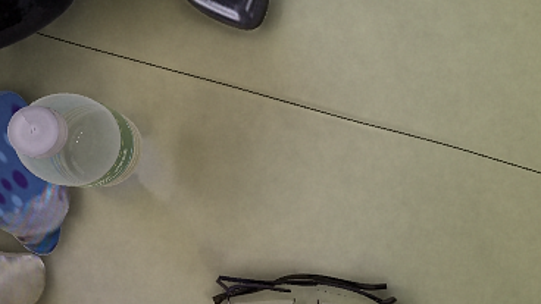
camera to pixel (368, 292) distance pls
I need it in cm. 91.3 centimetres
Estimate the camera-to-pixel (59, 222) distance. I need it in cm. 91.7 centimetres
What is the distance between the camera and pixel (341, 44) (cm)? 92.4 centimetres
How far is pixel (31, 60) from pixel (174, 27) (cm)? 11.7 centimetres
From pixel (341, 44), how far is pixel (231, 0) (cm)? 9.3 centimetres
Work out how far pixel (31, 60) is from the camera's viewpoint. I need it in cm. 93.8 centimetres
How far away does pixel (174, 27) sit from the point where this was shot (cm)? 93.2 centimetres
